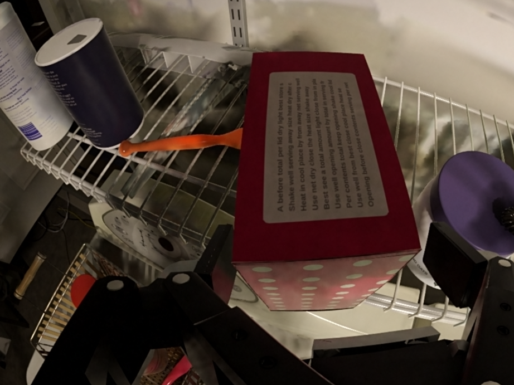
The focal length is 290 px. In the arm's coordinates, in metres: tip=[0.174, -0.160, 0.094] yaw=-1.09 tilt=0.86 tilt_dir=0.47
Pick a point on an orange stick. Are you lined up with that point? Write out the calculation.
Orange stick: pixel (160, 145)
Going straight down, the gripper lands at: (310, 283)
Offset right in the picture ≈ -0.156 m
Offset up in the picture ≈ 0.140 m
Picture right, in the arm's axes = (cos(yaw), sin(yaw)) = (cos(-1.09), sin(-1.09)) = (0.462, -0.887)
Picture up, in the arm's axes = (-sin(yaw), cos(yaw)) = (0.887, 0.462)
Move = offset right × picture right + offset up × picture up = -0.156 × (0.462, -0.887) + 0.140 × (0.887, 0.462) = (0.052, 0.203) m
Target = tip + move = (0.174, -0.160) + (0.052, 0.203) = (0.226, 0.043) m
Length of the move = √(0.052² + 0.203²) = 0.210 m
Lined up (within 0.02 m)? 0.210 ≥ 0.02, so no
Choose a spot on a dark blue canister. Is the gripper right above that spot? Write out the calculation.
Dark blue canister: pixel (73, 71)
Going straight down, the gripper lands at: (310, 283)
Offset right in the picture ≈ -0.221 m
Offset up in the picture ≈ 0.148 m
Picture right, in the arm's axes = (cos(yaw), sin(yaw)) = (cos(-1.09), sin(-1.09)) = (0.462, -0.887)
Picture up, in the arm's axes = (-sin(yaw), cos(yaw)) = (0.887, 0.462)
Move = offset right × picture right + offset up × picture up = -0.221 × (0.462, -0.887) + 0.148 × (0.887, 0.462) = (0.029, 0.264) m
Target = tip + move = (0.174, -0.160) + (0.029, 0.264) = (0.203, 0.104) m
Length of the move = √(0.029² + 0.264²) = 0.266 m
Lined up (within 0.02 m)? 0.266 ≥ 0.02, so no
